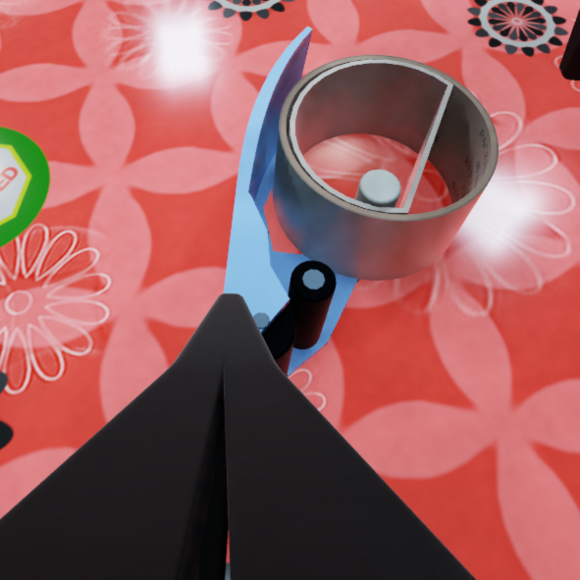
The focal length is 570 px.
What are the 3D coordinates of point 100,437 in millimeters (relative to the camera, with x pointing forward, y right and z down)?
(63, -21, 16)

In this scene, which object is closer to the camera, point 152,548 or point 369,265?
point 152,548

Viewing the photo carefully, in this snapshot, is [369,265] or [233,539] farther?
[369,265]

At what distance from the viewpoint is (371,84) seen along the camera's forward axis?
23.7 centimetres

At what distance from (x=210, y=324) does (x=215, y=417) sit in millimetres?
27

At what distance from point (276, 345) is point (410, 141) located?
5.47 inches

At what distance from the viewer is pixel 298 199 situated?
0.697ft

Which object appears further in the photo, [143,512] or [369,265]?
[369,265]

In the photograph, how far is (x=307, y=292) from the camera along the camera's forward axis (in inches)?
7.05

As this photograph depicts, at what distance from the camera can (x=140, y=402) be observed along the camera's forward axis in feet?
0.232

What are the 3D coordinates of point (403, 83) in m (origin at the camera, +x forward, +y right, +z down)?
(0.235, 0.047, -0.087)

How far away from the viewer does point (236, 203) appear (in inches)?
7.22

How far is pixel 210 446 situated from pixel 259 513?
0.050 ft

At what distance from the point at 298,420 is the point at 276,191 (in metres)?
0.177

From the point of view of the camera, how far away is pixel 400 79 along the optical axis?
23.3cm

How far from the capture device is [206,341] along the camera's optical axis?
9.0cm

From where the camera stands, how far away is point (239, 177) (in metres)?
0.188

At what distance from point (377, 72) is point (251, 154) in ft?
0.251

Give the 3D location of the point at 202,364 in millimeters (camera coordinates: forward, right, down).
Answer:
(82, -13, 10)

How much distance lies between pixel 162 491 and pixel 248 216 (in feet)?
0.438

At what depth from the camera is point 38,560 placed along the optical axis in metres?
0.047
